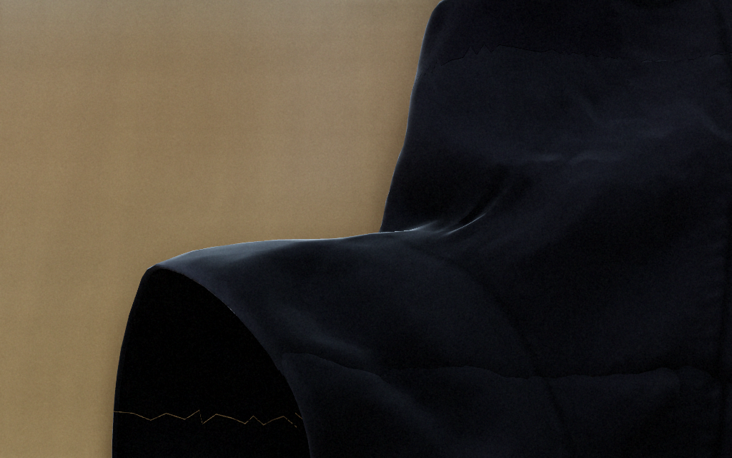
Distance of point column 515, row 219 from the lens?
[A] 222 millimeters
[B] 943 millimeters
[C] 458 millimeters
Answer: A
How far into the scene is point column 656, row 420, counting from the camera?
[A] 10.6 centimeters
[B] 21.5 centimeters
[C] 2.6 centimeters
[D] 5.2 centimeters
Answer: B
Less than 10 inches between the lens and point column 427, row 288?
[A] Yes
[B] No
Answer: A
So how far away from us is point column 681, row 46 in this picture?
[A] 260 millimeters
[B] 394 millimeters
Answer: A
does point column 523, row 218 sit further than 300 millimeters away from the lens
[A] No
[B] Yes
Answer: A
